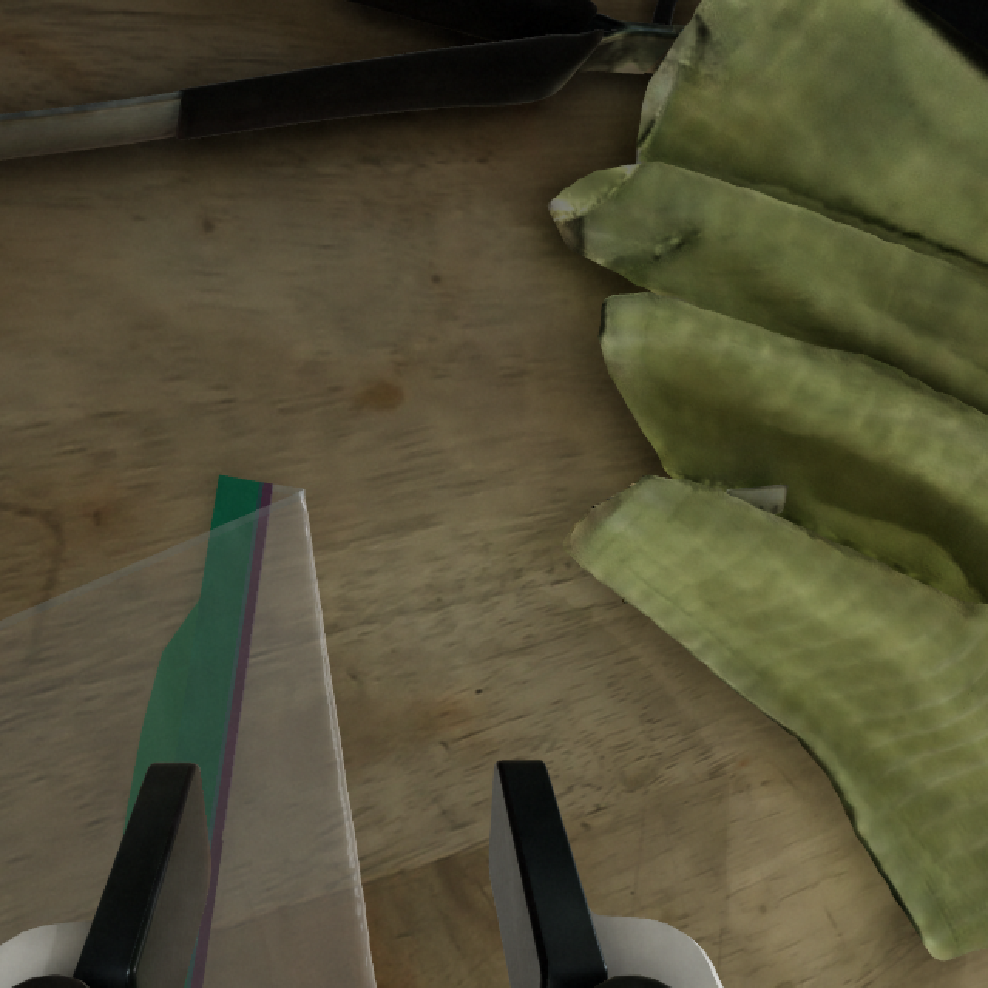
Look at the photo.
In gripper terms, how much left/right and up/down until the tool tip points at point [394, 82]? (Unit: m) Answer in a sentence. The lateral and vertical move bringing the gripper in line with point [394, 82] is 0.010 m right and 0.118 m up.
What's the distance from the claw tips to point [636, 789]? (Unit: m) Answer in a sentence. The straight-line distance between the gripper tips and point [636, 789] is 0.143 m.
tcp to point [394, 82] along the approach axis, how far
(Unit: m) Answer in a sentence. To be level with point [394, 82], the gripper must still advance 0.147 m.
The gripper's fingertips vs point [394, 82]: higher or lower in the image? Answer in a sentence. The gripper's fingertips are lower in the image.
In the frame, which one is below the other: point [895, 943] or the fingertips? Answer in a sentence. In the frame, point [895, 943] is below the fingertips.
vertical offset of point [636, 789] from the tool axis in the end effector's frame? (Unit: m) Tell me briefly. Shift 0.070 m down.
